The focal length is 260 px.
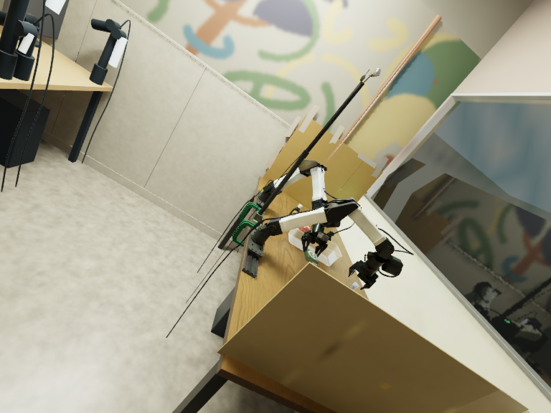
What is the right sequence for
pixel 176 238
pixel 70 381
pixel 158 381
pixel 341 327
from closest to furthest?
pixel 341 327 < pixel 70 381 < pixel 158 381 < pixel 176 238

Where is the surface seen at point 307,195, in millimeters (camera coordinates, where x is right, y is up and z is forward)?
(268, 97, 2226)

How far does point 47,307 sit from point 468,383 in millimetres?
1606

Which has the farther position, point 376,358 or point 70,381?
point 70,381

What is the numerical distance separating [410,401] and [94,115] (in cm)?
250.4

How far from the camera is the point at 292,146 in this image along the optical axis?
206.9cm

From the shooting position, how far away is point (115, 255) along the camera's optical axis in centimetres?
162.0

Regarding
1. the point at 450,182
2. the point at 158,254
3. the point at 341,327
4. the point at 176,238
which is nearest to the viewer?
the point at 341,327

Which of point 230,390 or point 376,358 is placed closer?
point 376,358

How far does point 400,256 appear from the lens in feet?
4.868

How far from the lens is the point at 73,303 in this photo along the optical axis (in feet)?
4.123

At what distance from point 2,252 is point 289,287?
1507mm

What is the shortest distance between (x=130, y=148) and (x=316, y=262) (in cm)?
178.3

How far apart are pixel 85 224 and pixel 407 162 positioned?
2289 millimetres

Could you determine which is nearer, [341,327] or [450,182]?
[341,327]

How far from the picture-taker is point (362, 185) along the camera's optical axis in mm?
2194

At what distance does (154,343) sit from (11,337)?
22.20 inches

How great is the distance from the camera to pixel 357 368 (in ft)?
2.206

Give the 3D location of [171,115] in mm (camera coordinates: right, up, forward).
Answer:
(-798, 700, 1999)

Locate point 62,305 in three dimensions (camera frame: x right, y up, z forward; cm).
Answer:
(-101.0, -46.8, 121.9)

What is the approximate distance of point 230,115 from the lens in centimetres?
199.7

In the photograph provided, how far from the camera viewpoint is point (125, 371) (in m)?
1.170

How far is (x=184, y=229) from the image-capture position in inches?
88.58
